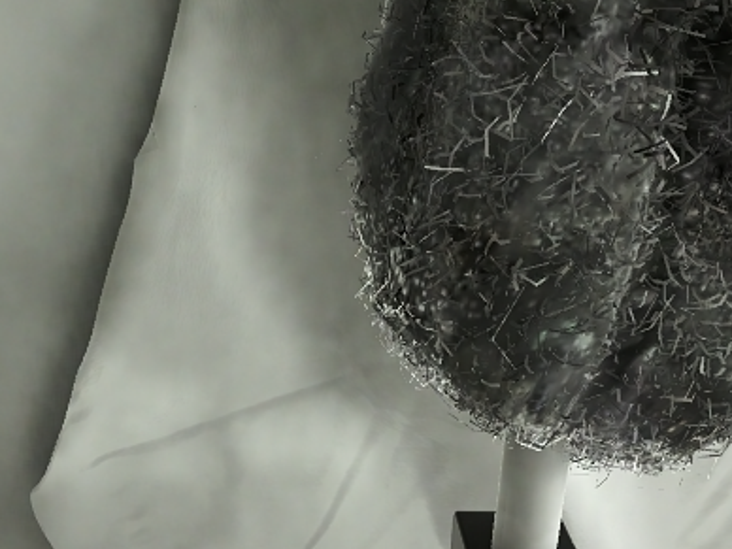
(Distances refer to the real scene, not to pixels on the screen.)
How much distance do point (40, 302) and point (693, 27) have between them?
14.5cm

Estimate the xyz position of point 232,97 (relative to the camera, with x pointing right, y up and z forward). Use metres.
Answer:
(-0.024, 0.032, 0.196)

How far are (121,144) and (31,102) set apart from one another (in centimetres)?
1.9

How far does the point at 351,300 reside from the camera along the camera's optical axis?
211 mm

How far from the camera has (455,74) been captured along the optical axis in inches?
4.76

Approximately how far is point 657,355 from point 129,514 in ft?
0.42

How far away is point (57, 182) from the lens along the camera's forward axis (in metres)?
0.20

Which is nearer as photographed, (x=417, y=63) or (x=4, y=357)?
(x=417, y=63)

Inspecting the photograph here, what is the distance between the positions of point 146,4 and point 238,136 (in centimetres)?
2.9

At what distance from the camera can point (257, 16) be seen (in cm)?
19.2

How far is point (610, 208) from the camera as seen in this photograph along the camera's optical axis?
111mm

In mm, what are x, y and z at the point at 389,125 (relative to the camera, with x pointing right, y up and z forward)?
(3, 19, 138)

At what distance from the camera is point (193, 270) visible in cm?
20.3

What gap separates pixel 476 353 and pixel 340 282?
0.09 m

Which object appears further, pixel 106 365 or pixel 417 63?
pixel 106 365

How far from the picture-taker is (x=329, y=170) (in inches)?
7.90

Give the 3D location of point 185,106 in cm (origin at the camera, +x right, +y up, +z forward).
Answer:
(-3.3, 3.0, 19.4)

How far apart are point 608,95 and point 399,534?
0.460 ft

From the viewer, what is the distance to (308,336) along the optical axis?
0.700ft

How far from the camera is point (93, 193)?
206mm

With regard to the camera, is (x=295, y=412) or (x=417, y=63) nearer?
(x=417, y=63)
